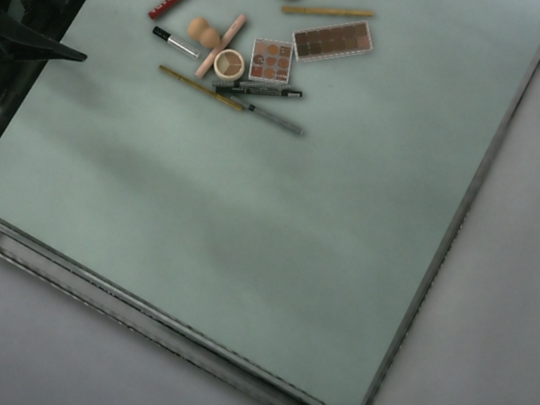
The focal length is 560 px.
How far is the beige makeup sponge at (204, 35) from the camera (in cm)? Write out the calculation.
True span ≈ 5.7 cm
Edge pixels: (190, 21), (216, 46)
Span in the image = √((216 - 190)² + (46 - 21)²) = 36 px
Distance from the camera = focal length · true span / span in the image = 560 · 5.7 / 36 = 88.7 cm
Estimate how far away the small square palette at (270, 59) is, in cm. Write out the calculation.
True span ≈ 7.2 cm
Edge pixels: (267, 81), (274, 39)
Span in the image = √((274 - 267)² + (81 - 39)²) = 43 px
Distance from the camera = focal length · true span / span in the image = 560 · 7.2 / 43 = 93.8 cm
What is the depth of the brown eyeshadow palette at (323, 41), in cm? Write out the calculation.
True span ≈ 12.8 cm
Edge pixels: (294, 46), (370, 35)
Span in the image = √((370 - 294)² + (46 - 35)²) = 77 px
Distance from the camera = focal length · true span / span in the image = 560 · 12.8 / 77 = 93.1 cm
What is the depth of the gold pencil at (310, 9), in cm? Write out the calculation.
True span ≈ 10.8 cm
Edge pixels: (281, 8), (345, 12)
Span in the image = √((345 - 281)² + (12 - 8)²) = 64 px
Distance from the camera = focal length · true span / span in the image = 560 · 10.8 / 64 = 94.5 cm
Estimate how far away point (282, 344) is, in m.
0.877
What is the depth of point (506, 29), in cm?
94.7
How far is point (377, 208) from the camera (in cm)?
90.6
